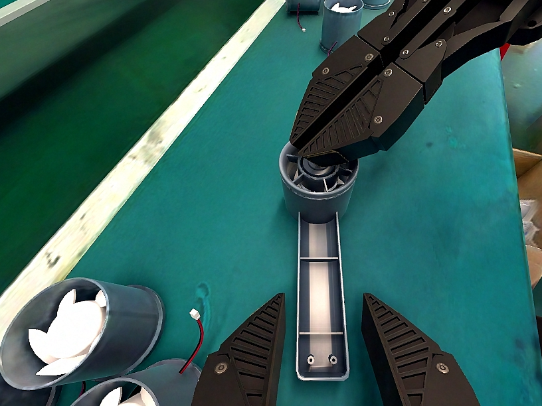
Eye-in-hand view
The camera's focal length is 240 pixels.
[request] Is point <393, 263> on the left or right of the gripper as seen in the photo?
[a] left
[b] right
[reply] b
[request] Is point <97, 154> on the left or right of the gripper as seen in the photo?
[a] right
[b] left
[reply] b
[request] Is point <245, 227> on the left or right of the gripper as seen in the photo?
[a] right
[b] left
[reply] b
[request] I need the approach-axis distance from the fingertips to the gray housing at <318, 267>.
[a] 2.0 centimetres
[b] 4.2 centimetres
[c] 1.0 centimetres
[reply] b
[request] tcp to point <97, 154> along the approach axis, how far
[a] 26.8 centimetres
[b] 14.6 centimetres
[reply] b
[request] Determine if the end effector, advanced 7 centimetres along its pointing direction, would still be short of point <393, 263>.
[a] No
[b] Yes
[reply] a
